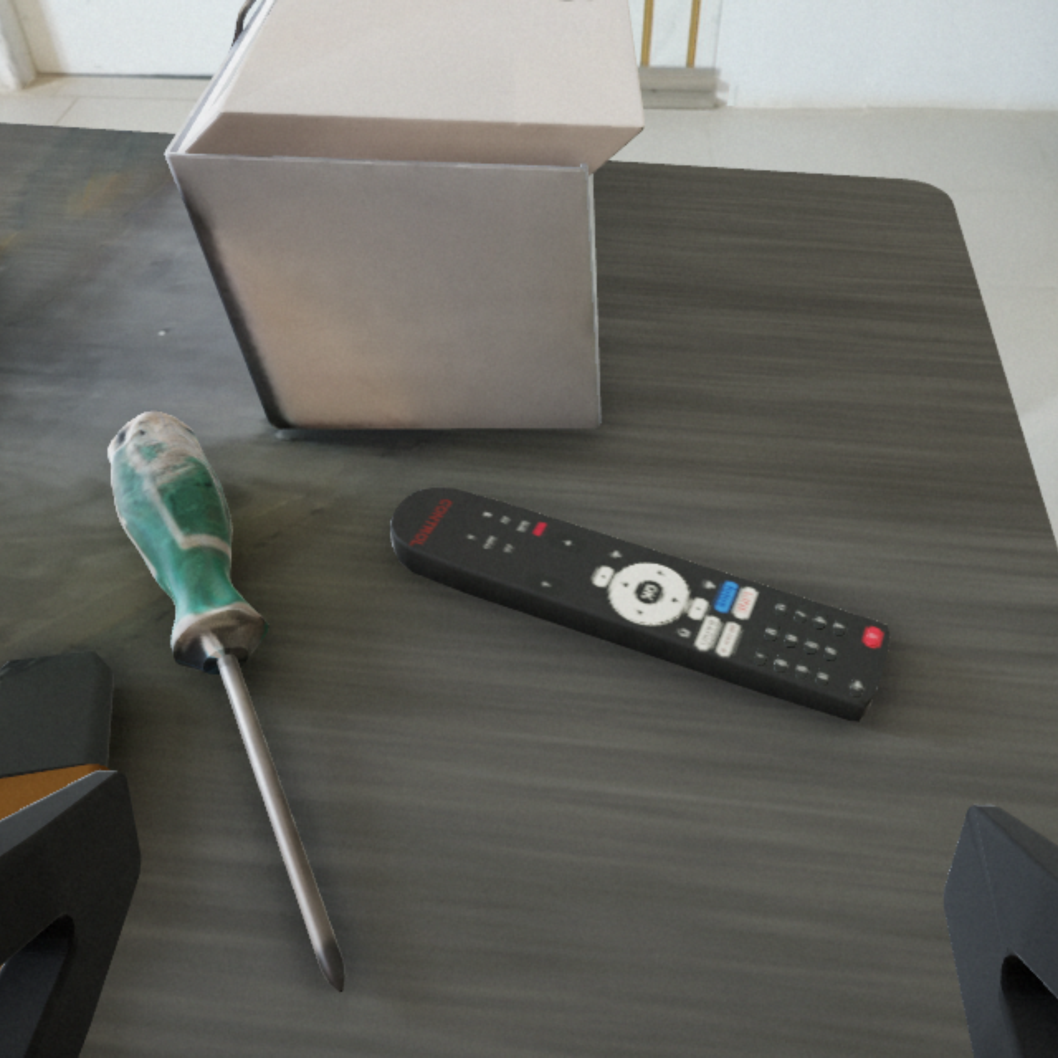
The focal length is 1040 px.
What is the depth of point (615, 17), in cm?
41.7
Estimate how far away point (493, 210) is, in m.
0.35
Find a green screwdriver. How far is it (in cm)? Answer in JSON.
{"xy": [174, 524], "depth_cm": 35.0}
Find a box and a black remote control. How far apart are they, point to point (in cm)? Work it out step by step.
Box: pixel (508, 339), depth: about 39.1 cm
Black remote control: pixel (470, 557), depth: about 36.3 cm
Gap in the image plane: about 8.2 cm
Depth gap = 39.1 - 36.3 = 2.8 cm
Straight-line distance = sqrt(gap in the image plane^2 + depth gap^2) = sqrt(8.2^2 + 2.8^2) = 8.7 cm
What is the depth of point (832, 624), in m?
0.35
